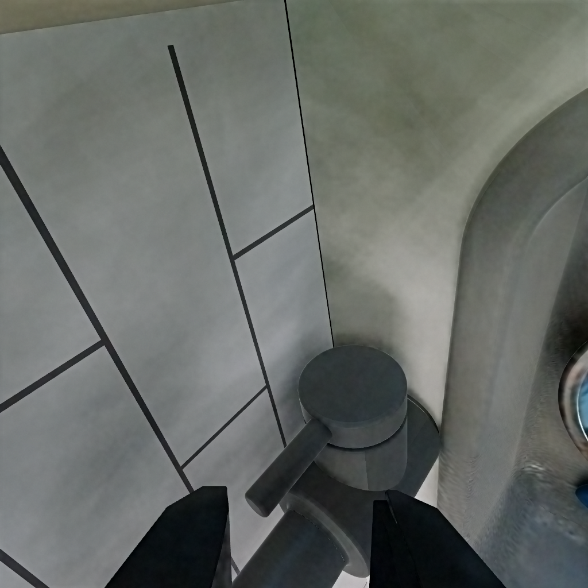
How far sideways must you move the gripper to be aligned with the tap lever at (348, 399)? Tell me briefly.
13 mm right, roughly.
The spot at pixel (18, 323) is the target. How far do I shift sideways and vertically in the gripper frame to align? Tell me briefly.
It's 52 mm left and 40 mm up.
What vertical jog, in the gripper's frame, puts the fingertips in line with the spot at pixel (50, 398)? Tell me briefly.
It's 23 mm up in the gripper's frame.
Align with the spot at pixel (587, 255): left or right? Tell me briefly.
Right.
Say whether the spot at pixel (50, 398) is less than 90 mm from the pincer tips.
yes
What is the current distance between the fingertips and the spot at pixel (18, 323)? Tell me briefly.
Distance is 66 mm.
